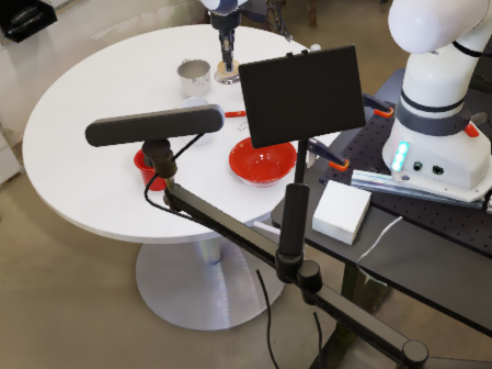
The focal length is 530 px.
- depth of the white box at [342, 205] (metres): 1.02
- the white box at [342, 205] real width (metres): 0.09
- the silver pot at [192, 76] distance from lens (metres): 1.57
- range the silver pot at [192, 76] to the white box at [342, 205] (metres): 0.76
